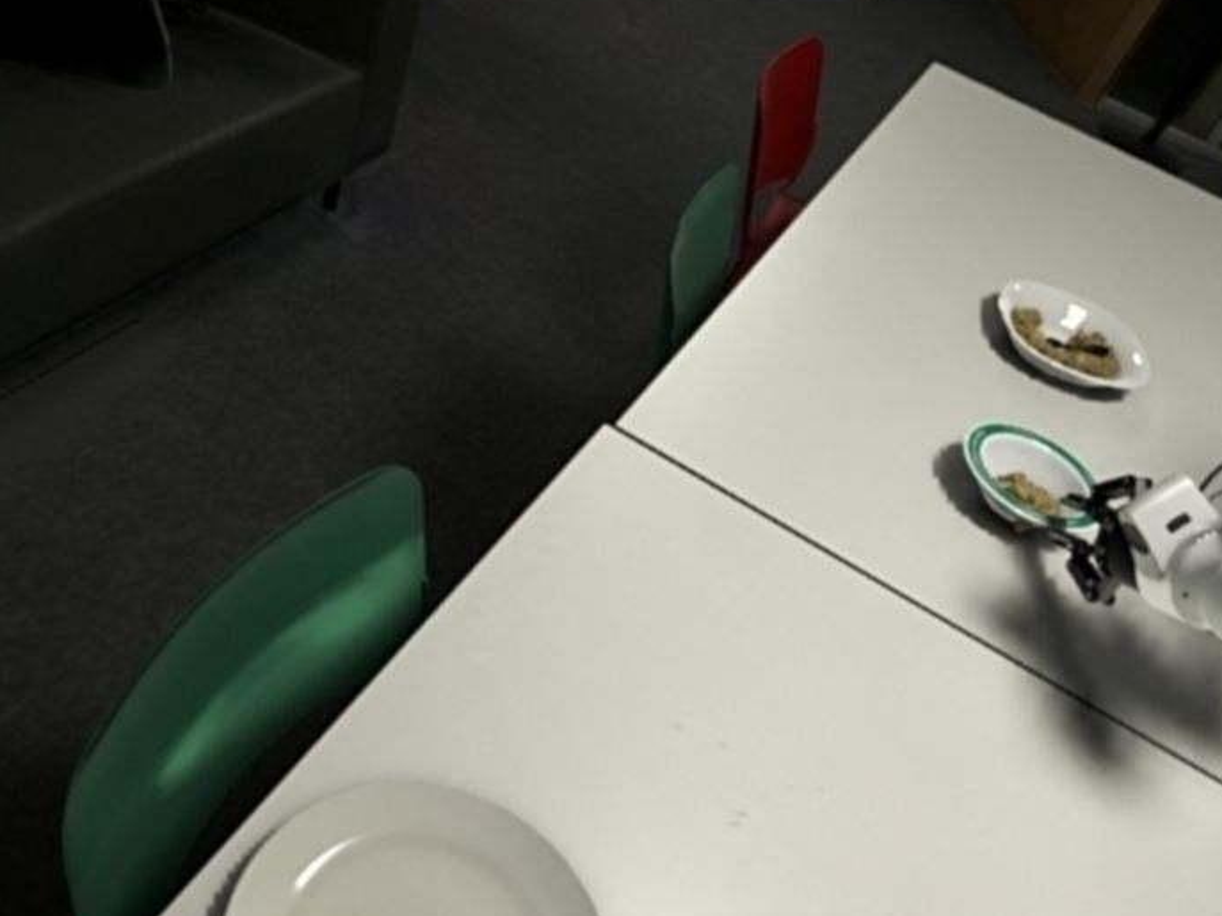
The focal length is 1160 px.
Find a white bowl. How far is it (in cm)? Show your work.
Pixel: (1133, 370)
Opposite edges: (999, 309), (1148, 368)
Size in pixels = sqrt((1148 - 999)**2 + (368 - 309)**2) = 160 px
Physical size ~ 20.9 cm
Distance = focal length * physical size / size in pixels = 1160 * 20.9 / 160 = 151.5 cm
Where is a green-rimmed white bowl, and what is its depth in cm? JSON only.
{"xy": [988, 459], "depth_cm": 133.2}
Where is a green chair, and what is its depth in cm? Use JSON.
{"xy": [691, 265], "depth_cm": 166.5}
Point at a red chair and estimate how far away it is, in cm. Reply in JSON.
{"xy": [788, 127], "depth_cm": 219.3}
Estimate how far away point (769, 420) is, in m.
1.314
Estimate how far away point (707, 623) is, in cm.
106.9
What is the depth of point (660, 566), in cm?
110.6
